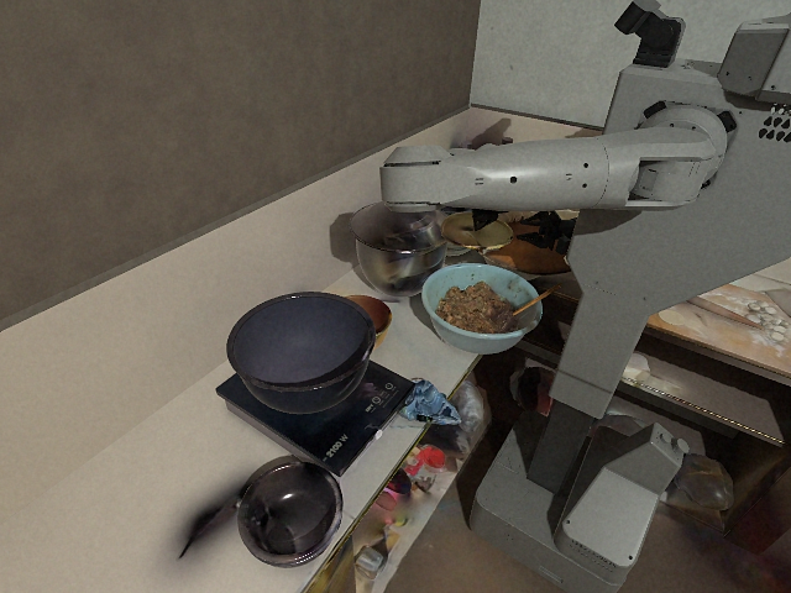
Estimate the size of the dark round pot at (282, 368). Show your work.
True size ≈ 31.1 cm
Edges: (226, 352), (372, 352)
Size in pixels = 372 - 226 = 146 px
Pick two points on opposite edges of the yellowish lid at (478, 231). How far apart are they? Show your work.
True size ≈ 20.3 cm
Edges: (441, 224), (511, 238)
Size in pixels = √((511 - 441)² + (238 - 224)²) = 71 px
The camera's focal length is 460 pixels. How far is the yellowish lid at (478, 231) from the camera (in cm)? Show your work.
Distance = focal length × true size / size in pixels = 460 × 20.3 / 71 = 131.5 cm
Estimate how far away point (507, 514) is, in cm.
152.5
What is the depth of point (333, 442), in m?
0.980
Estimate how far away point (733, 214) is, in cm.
85.5
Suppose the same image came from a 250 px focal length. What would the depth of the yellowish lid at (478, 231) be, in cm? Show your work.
Distance = focal length × true size / size in pixels = 250 × 20.3 / 71 = 71.5 cm
